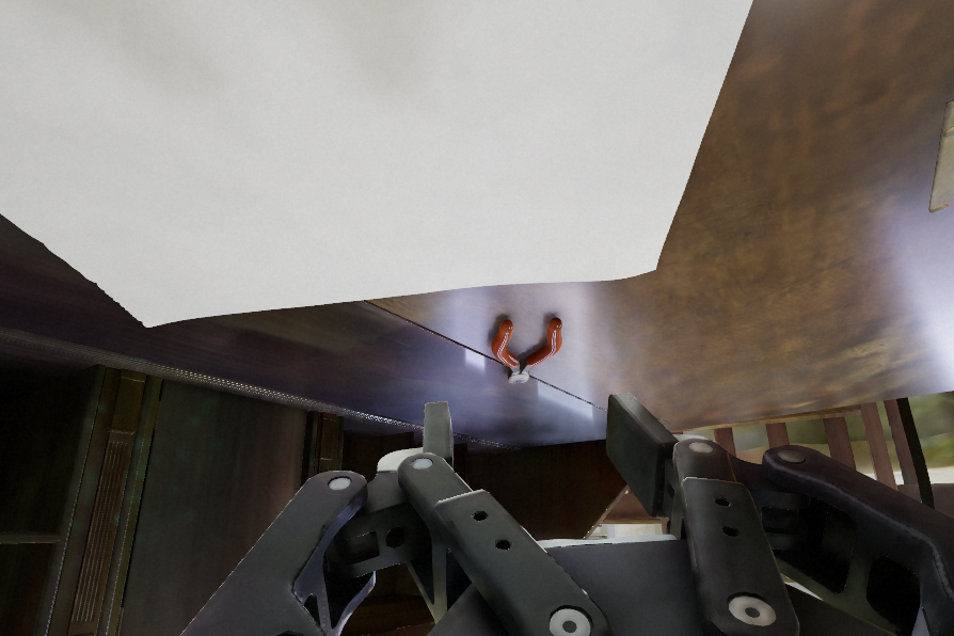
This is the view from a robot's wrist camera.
Q1. To get my fingers lined up with the point at (112,526), which way and how far do I move sideways?
[A] 11 inches to the left
[B] 11 inches to the right
A1. [A]

Q2. Please check if the fingers are aligned to the red pliers within 0.34 inches.
[A] No
[B] Yes
A2. [A]

Q3. pointing at the point at (624,100): required horizontal and vertical move
[A] 1 inch to the right / 4 inches down
[B] 1 inch to the left / 4 inches down
[C] 1 inch to the left / 4 inches up
[D] 1 inch to the right / 4 inches up
A3. [D]

Q4. How much more forward travel do the fingers need to be level with the point at (624,100)?
[A] 2 inches
[B] 1 inch
A4. [B]

Q5. Give the along-axis distance from the fingertip plane to the red pliers.
[A] 47 inches
[B] 24 inches
[C] 13 inches
[D] 7 inches
A5. [D]

